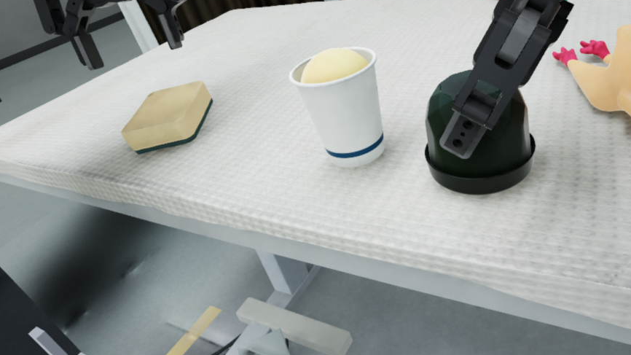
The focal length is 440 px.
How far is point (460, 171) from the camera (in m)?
0.308
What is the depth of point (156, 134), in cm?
48.0
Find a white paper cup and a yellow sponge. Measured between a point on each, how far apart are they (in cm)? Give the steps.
White paper cup: at (355, 128), depth ≈ 35.6 cm
Yellow sponge: at (175, 104), depth ≈ 51.4 cm
Gap across the image ≈ 22.1 cm
Depth gap = 51.4 - 35.6 = 15.8 cm
Total distance = √(gap across the image² + depth gap²) = √(22.1² + 15.8²) = 27.2 cm
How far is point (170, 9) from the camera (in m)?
0.469
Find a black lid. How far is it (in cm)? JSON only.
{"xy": [504, 183], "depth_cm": 30.5}
